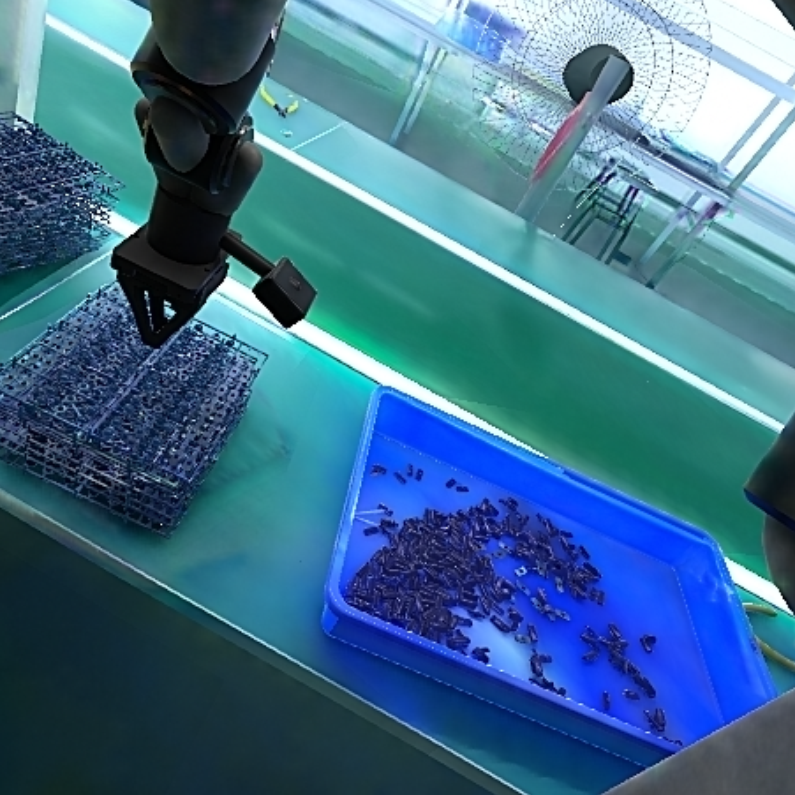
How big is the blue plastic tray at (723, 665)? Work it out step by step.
True size ~ 45.6 cm
Opposite edges: (344, 504), (773, 683)
Size in pixels = sqrt((773 - 344)**2 + (683 - 504)**2) = 465 px
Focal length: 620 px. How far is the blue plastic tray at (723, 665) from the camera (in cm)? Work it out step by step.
Depth = focal length * true size / size in pixels = 620 * 45.6 / 465 = 60.8 cm
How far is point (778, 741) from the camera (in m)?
0.287
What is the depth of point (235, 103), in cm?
33.8
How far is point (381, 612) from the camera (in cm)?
55.0
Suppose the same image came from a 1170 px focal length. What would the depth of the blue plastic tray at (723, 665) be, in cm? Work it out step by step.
Depth = focal length * true size / size in pixels = 1170 * 45.6 / 465 = 114.7 cm
